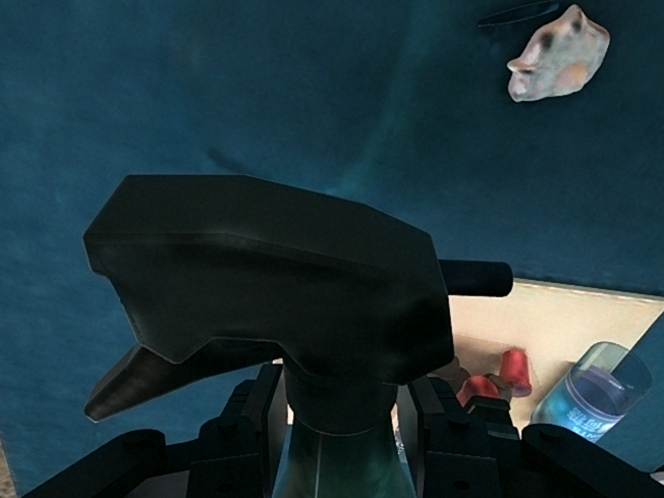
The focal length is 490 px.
I'd like the distance from the camera to point (x=170, y=481). -> 101 millimetres
Which has the larger depth value, point (x=498, y=423) or point (x=413, y=342)? -> point (x=498, y=423)
need distance point (x=413, y=342) to point (x=351, y=491) -> 49 millimetres
depth check: point (x=567, y=57) vs point (x=579, y=446), which is farther -> point (x=567, y=57)
